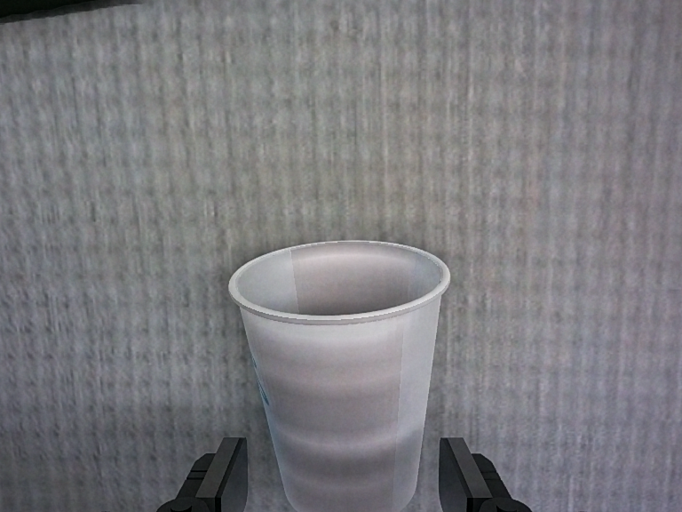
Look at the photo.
From the current fingertip position, pixel (190, 111) is reached by moving 5.8 centimeters left, 11.6 centimeters up and 5.1 centimeters forward.
To center on pixel (511, 391), the arm must translate right.
Pixel (56, 316) appears at a camera distance of 23.1 centimeters.
The planar move that aligns the end effector with pixel (56, 316) is 11.7 centimeters left and 3.5 centimeters up.
In the gripper's frame, pixel (511, 391) sits relative to its pointing line, up or down, at 0.2 centimeters up.
Pixel (511, 391) lies ahead of the gripper tips, along the gripper axis, by 5.9 centimeters.
